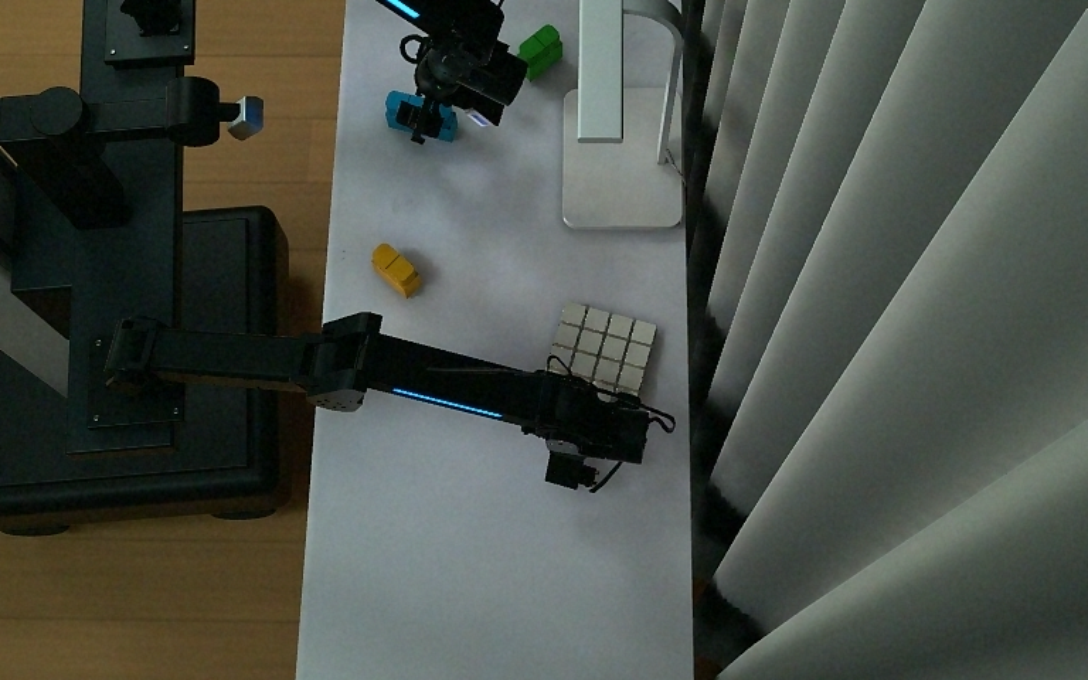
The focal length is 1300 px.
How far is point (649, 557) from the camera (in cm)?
162.9
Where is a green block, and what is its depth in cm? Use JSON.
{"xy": [550, 43], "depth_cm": 179.7}
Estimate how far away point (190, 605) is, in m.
2.366
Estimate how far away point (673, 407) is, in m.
1.690
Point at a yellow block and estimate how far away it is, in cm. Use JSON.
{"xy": [390, 265], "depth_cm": 169.8}
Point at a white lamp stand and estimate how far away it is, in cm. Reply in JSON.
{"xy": [608, 159], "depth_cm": 178.3}
